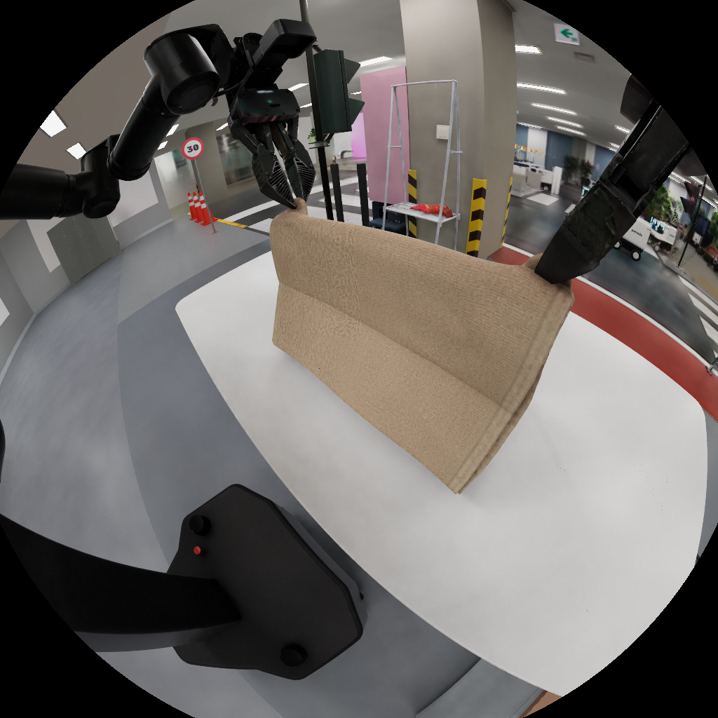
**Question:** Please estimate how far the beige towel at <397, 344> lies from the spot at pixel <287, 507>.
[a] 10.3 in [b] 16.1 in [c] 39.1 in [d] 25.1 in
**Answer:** c

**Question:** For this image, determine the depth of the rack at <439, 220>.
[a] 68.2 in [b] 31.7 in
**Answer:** a

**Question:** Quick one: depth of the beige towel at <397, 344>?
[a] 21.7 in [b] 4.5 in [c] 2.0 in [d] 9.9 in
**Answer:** d

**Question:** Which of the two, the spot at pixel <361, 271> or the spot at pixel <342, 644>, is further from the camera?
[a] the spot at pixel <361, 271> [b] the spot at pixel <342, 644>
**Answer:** b

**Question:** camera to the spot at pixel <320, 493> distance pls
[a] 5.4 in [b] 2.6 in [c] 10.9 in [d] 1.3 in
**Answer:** c

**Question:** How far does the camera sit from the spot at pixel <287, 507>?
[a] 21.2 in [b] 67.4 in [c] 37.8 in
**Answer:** c

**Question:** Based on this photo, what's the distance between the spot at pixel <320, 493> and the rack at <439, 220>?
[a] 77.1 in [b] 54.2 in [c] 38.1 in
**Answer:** a

